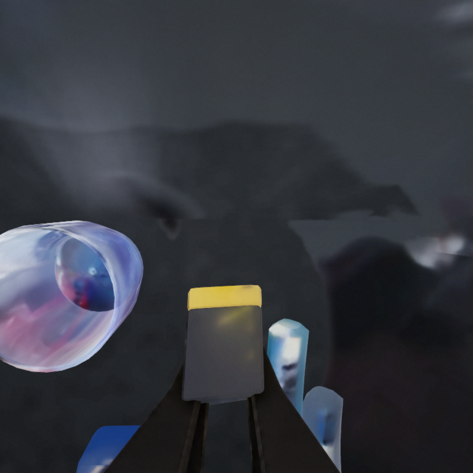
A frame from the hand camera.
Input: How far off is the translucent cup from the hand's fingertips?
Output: 0.13 meters.
